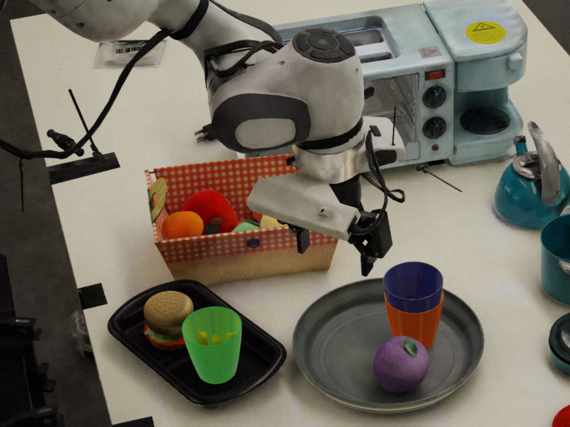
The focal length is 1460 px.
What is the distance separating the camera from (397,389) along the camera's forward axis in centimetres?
185.1

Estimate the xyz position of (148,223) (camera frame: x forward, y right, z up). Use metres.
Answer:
(2.212, -0.207, -0.015)

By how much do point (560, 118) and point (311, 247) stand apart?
0.560 metres

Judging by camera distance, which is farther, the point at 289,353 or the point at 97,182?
the point at 97,182

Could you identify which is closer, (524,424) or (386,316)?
(524,424)

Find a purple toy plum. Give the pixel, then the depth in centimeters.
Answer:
[393,357], 182.8 centimeters

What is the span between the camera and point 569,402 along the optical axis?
72.97 inches

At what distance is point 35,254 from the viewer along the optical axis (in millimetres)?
3445

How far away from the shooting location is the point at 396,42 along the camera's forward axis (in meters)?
2.198

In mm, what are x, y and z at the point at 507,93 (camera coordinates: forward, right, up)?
(2328, 355, 191)

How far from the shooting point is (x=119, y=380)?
1.936 meters

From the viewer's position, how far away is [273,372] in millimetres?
1888

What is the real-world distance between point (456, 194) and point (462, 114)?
164 millimetres

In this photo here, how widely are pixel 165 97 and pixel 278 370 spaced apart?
748mm

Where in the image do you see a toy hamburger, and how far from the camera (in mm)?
[170,312], 1942 mm

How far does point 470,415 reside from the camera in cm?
184.5

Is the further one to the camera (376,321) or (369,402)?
(376,321)

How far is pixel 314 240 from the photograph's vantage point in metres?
2.041

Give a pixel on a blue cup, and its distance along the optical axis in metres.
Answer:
(425, 282), 1.929 metres

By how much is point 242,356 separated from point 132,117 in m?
0.640

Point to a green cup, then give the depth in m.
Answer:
(220,363), 1.881 m
